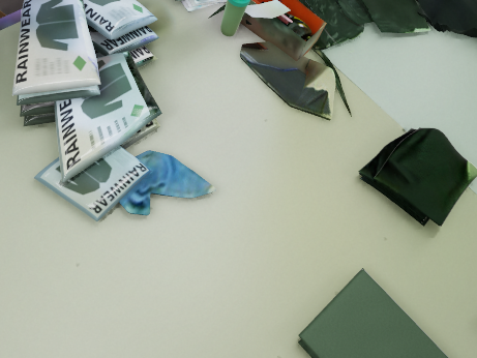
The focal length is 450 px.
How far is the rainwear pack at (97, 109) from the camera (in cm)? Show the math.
Real size ≈ 30.1 cm
Opposite edges: (57, 136), (142, 79)
Size in pixels = sqrt((142 - 57)^2 + (136 - 79)^2) = 102 px
Distance from the camera = focal length * real size / size in pixels = 450 * 30.1 / 102 = 132.8 cm
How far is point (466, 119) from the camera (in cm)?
163.9
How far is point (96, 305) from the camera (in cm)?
113.6
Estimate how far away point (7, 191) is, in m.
1.229
